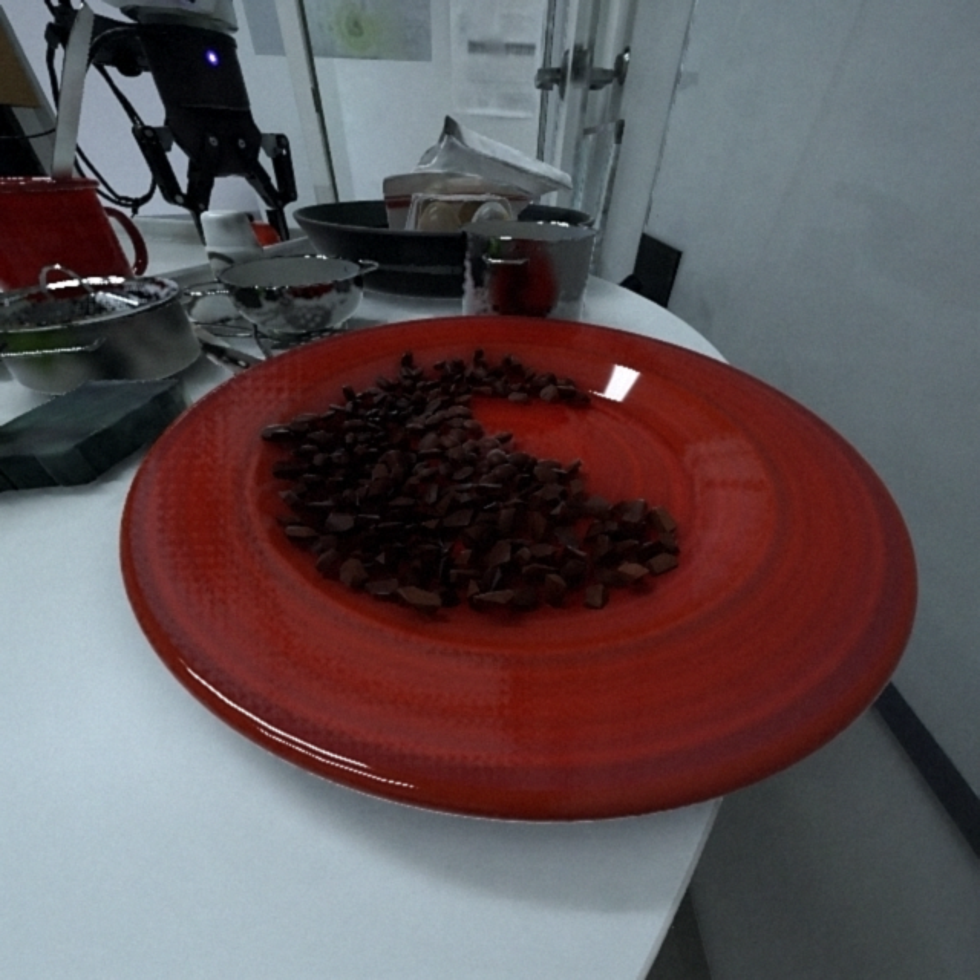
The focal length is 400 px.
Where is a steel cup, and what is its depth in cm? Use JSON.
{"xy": [542, 285], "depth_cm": 25.3}
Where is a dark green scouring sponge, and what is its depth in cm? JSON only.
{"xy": [34, 438], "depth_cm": 15.7}
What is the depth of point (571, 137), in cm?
93.9
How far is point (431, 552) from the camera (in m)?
0.122
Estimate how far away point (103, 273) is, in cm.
29.6
